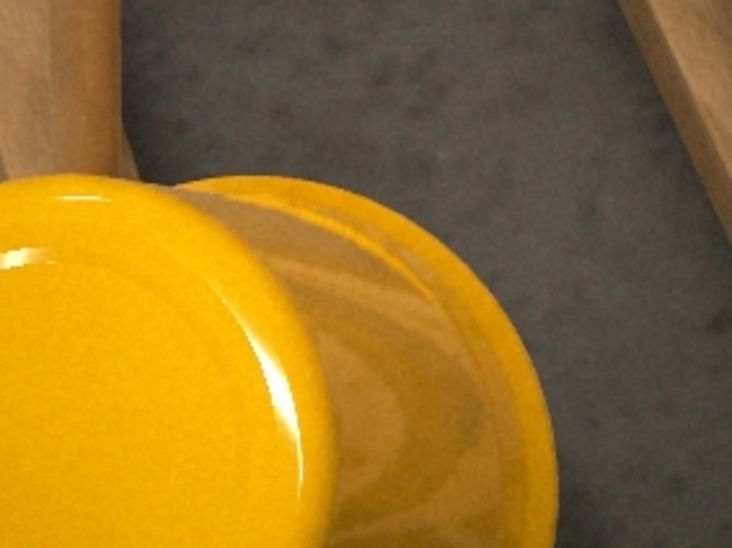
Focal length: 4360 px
- the spot at pixel (425,510) z distance from camera (mm): 482
- proximity winner the spot at pixel (446,308) vs the spot at pixel (337,9): spot at pixel (446,308)
- the spot at pixel (42,526) depth from viewpoint (mm): 459
- sensor-to-spot at pixel (257,541) distance (mm): 452
- the spot at pixel (42,526) / the spot at pixel (257,541) distance (mm): 24
- the spot at pixel (350,533) camera distance (mm): 461
- the spot at pixel (262,239) z-depth (mm): 468
